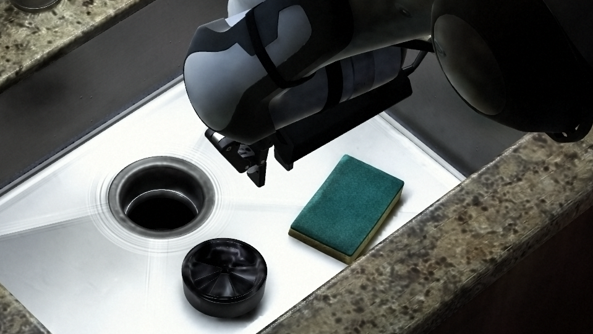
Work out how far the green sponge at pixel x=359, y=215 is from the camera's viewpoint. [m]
2.03 m
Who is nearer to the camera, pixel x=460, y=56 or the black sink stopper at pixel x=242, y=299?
pixel x=460, y=56
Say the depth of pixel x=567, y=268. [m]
2.07 m
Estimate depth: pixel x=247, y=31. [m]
1.43 m
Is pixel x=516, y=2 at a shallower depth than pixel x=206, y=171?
yes
